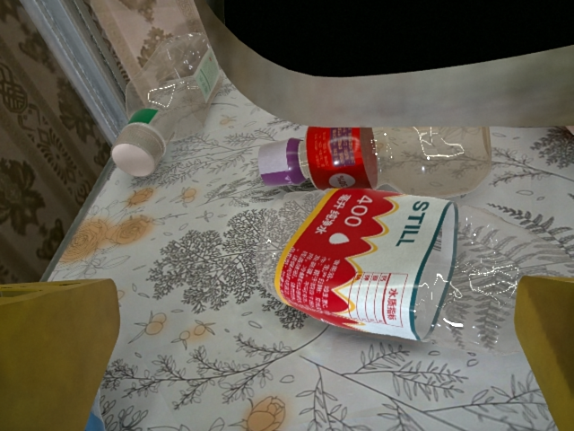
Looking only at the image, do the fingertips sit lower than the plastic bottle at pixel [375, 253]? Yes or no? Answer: Yes.
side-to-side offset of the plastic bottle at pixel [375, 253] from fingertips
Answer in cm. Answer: right: 3.4
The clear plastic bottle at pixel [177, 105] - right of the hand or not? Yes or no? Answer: No.
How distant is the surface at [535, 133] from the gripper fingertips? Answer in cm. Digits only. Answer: 26.5
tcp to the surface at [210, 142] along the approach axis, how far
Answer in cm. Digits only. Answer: 30.8
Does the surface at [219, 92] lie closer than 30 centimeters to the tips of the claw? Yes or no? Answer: No.
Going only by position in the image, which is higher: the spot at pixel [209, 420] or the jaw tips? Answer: The jaw tips.
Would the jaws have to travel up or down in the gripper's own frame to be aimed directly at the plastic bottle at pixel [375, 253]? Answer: down
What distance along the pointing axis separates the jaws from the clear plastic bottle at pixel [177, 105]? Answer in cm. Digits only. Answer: 29.7
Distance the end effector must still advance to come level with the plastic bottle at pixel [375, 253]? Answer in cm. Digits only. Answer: 9.7
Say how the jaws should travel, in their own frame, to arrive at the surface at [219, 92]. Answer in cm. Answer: left: 7.7, then up: 2.5, then forward: 39.1
